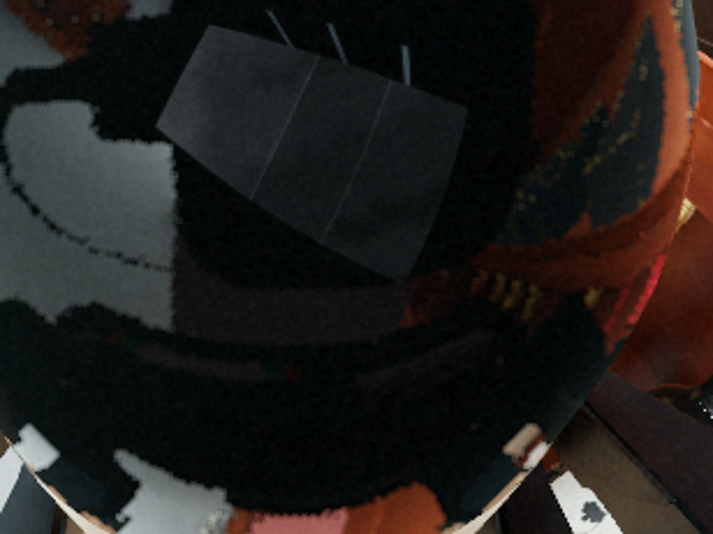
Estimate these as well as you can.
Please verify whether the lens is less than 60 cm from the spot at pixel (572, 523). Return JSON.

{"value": true}

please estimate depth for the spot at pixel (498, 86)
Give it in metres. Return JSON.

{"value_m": 0.019}

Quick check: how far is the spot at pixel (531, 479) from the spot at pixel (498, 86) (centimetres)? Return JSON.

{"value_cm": 8.8}

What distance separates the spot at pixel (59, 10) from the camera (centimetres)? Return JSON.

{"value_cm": 1.6}

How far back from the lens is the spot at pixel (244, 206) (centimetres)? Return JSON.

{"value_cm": 1.9}

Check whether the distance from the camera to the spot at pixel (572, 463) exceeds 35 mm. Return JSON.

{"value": true}

